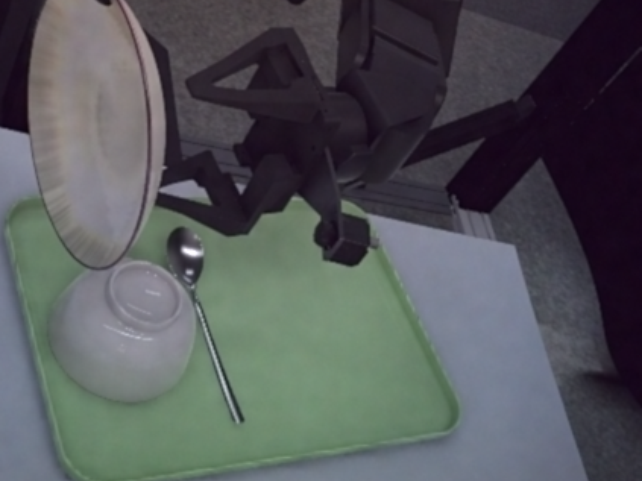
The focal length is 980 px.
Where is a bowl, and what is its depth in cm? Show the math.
Position in the image: (132, 310)
Endpoints: (74, 280), (176, 382)
Apparent size = √((176 - 74)² + (382 - 280)²) = 144 px
Physical size ≈ 11.2 cm
Depth = focal length · physical size / apparent size = 980 · 11.2 / 144 = 76.2 cm
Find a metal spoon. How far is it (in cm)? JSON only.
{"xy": [182, 254], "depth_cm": 86.3}
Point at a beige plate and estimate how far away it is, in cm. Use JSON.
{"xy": [107, 135], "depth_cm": 63.2}
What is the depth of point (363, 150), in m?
0.682
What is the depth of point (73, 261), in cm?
81.5
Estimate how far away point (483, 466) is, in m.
0.865
